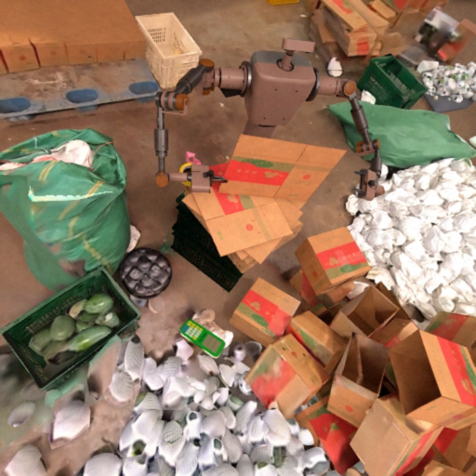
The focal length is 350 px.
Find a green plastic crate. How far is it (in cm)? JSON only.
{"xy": [101, 276], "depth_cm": 196.0}
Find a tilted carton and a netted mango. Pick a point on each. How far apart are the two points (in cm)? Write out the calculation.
Tilted carton: pixel (431, 390), depth ≈ 164.9 cm
Netted mango: pixel (212, 366), depth ≈ 196.9 cm
Offset in the image plane ≈ 105.5 cm
Depth offset = 196.9 - 164.9 = 32.0 cm
Distance = √(offset in the image plane² + depth offset²) = √(105.5² + 32.0²) = 110.2 cm
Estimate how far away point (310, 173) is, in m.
1.660
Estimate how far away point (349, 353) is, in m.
1.949
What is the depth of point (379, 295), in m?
2.040
